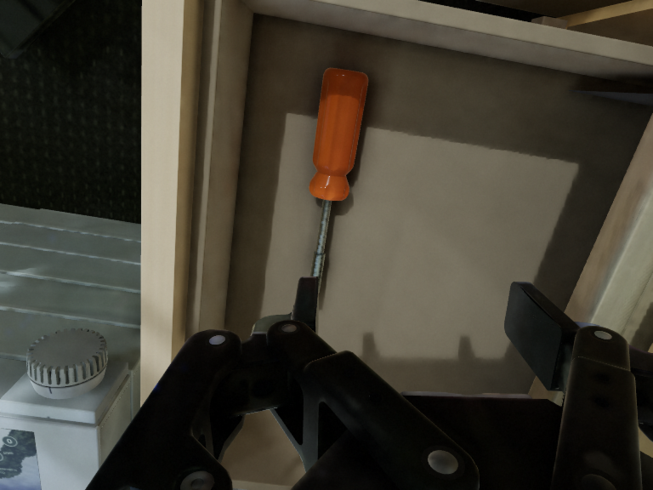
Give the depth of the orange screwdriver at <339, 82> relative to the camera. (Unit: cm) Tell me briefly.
The camera is 27.5 cm from the orange screwdriver at <339, 82>.
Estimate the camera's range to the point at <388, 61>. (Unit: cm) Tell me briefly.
It's 29.8 cm away.
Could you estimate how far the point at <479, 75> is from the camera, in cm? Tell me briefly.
It's roughly 30.1 cm from the lens.
